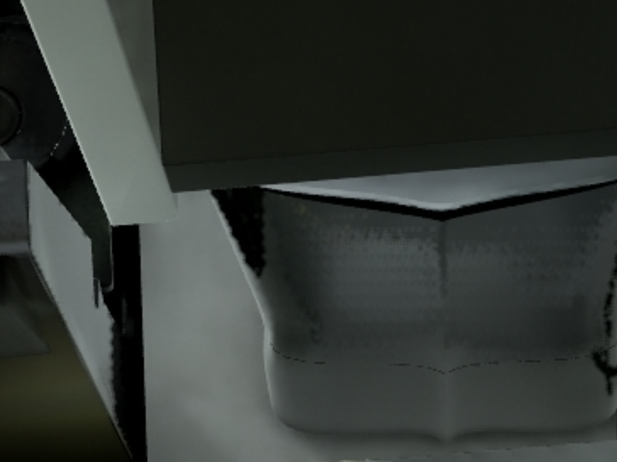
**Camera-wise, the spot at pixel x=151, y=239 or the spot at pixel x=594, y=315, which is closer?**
spot at pixel x=594, y=315

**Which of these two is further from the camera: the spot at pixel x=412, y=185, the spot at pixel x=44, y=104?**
spot at pixel x=44, y=104

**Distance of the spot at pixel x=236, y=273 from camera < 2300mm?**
yes

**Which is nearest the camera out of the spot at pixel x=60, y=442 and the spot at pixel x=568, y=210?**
spot at pixel x=568, y=210

